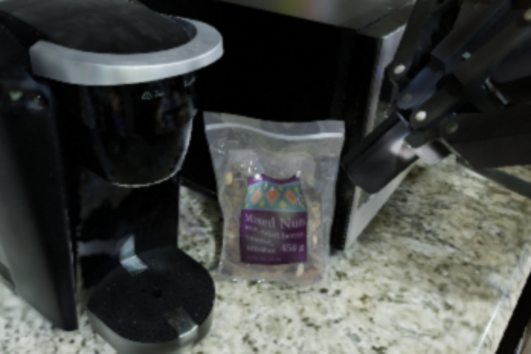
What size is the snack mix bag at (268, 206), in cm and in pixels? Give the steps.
Real size ≈ 18.0 cm
Edges: (263, 280), (274, 122)
Size in pixels = √((274 − 263)² + (280 − 122)²) = 158 px
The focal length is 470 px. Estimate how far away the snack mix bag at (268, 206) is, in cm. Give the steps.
Depth = focal length × real size ÷ size in pixels = 470 × 18.0 ÷ 158 = 53.5 cm
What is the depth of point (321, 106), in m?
0.50
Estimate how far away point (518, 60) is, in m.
0.18
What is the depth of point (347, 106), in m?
0.48
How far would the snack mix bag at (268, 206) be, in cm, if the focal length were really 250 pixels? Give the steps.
Depth = focal length × real size ÷ size in pixels = 250 × 18.0 ÷ 158 = 28.5 cm
